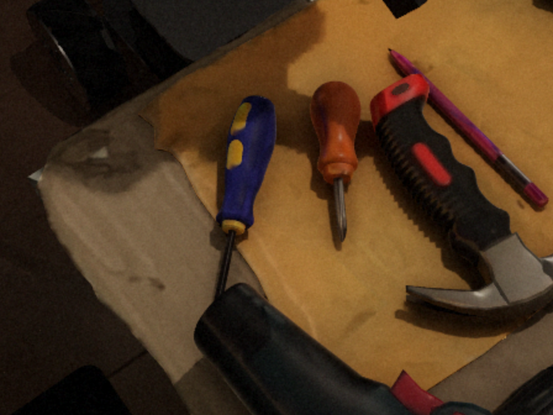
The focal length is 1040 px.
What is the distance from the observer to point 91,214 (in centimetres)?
61.8

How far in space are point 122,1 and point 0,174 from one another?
33.5 cm

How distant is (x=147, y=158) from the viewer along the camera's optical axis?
634mm

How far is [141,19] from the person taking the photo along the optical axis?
4.881ft

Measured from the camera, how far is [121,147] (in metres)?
0.640

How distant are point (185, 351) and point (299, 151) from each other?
141mm

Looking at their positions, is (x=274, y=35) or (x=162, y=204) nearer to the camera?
(x=162, y=204)

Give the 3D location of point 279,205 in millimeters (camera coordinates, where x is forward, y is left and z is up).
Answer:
(606, -2, 1)

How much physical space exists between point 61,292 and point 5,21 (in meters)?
0.552

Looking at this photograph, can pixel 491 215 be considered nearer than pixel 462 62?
Yes

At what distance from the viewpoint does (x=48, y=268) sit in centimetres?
156.0

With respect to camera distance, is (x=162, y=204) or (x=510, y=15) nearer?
(x=162, y=204)

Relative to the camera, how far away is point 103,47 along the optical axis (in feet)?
5.153

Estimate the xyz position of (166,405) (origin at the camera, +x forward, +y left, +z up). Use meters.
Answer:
(1.431, 0.152, -0.273)

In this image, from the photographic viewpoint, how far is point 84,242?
1.995 ft

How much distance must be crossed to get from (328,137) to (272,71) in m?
0.080

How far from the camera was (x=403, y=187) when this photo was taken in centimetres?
60.4
